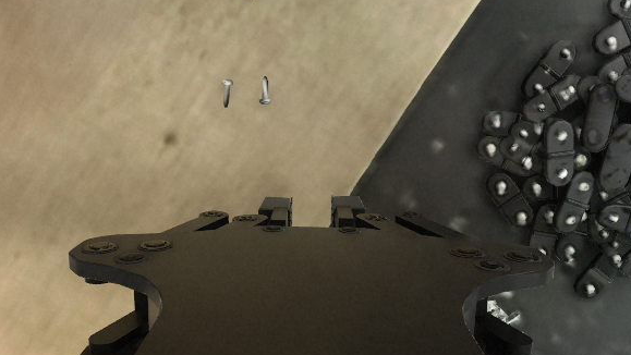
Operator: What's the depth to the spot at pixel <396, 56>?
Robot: 18.6cm.
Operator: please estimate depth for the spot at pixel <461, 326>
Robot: 7.3cm.
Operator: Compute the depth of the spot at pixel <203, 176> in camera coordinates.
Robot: 19.6cm.
